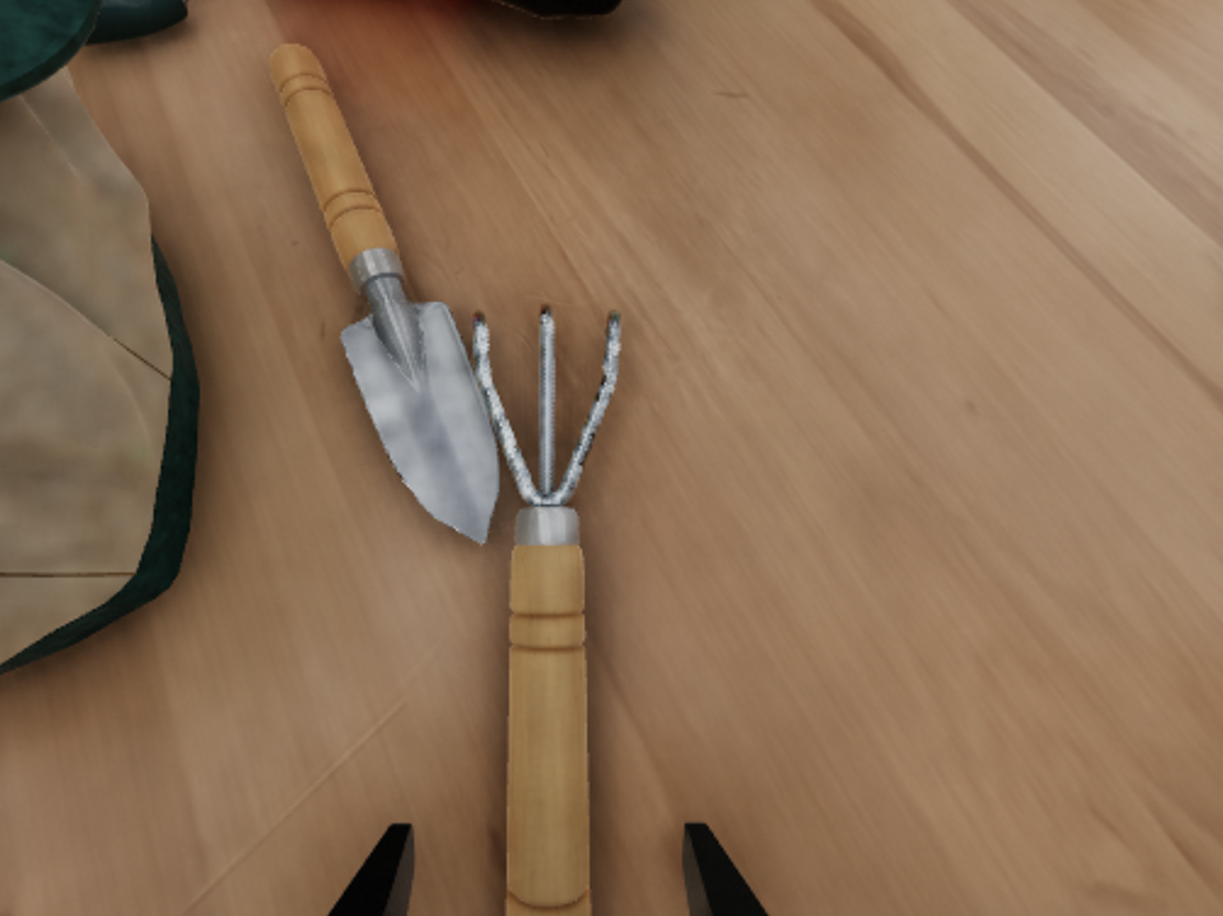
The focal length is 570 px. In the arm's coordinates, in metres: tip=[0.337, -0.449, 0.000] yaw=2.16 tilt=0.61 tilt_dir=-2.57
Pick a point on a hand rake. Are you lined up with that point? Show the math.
Hand rake: at (542, 753)
Going straight down, the gripper lands at: (548, 821)
Gap right in the image ≈ -0.002 m
Gap up in the image ≈ 0.012 m
Image right, in the arm's axes = (cos(yaw), sin(yaw)) = (cos(2.16), sin(2.16)) = (-0.556, 0.831)
Image up, in the arm's axes = (-sin(yaw), cos(yaw)) = (-0.831, -0.556)
Move = gap right · image right + gap up · image up = -0.002 · (-0.556, 0.831) + 0.012 · (-0.831, -0.556) = (-0.009, -0.008) m
Target = tip + move = (0.337, -0.449) + (-0.009, -0.008) = (0.328, -0.457) m
Distance to move = √((-0.009)² + (-0.008)²) = 0.012 m
Lined up (within 0.02 m)? 0.012 < 0.02, so yes
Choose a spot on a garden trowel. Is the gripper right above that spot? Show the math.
Garden trowel: at (395, 354)
Going straight down, the gripper lands at: (548, 821)
Gap right in the image ≈ -0.042 m
Gap up in the image ≈ 0.104 m
Image right, in the arm's axes = (cos(yaw), sin(yaw)) = (cos(2.16), sin(2.16)) = (-0.556, 0.831)
Image up, in the arm's axes = (-sin(yaw), cos(yaw)) = (-0.831, -0.556)
Move = gap right · image right + gap up · image up = -0.042 · (-0.556, 0.831) + 0.104 · (-0.831, -0.556) = (-0.063, -0.093) m
Target = tip + move = (0.337, -0.449) + (-0.063, -0.093) = (0.274, -0.542) m
Distance to move = √((-0.063)² + (-0.093)²) = 0.112 m
Lined up (within 0.02 m)? 0.112 ≥ 0.02, so no
